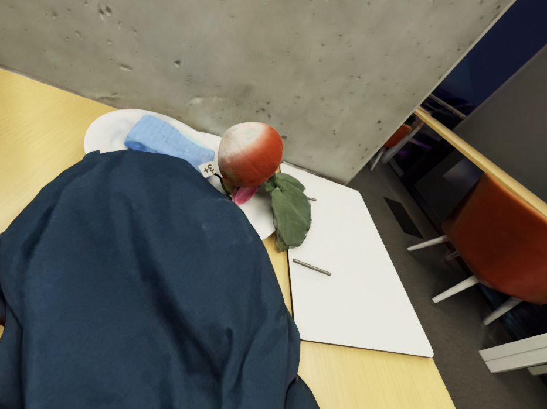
<question>Estimate depth: the chair seen at (527, 247). [cm] Leave out the unit.</question>
<answer>116.1</answer>
<question>In this picture, how far from the camera is pixel (278, 138) (cm)? Leave out the unit.</question>
<answer>27.0</answer>
<question>Estimate, in the real 3D scene, the distance from the chair seen at (527, 247) to pixel (278, 138). [cm] Leave out the unit.</question>
<answer>151.1</answer>
<question>Pixel (203, 65) and pixel (2, 254): distance (cm)? Leave out the unit.</question>
<answer>30.3</answer>
<question>Which one is deeper in the image, pixel (319, 263) or pixel (316, 173)?</question>
<answer>pixel (316, 173)</answer>
<question>the depth at pixel (203, 65) (cm)? Leave out the unit.</question>
<answer>31.1</answer>
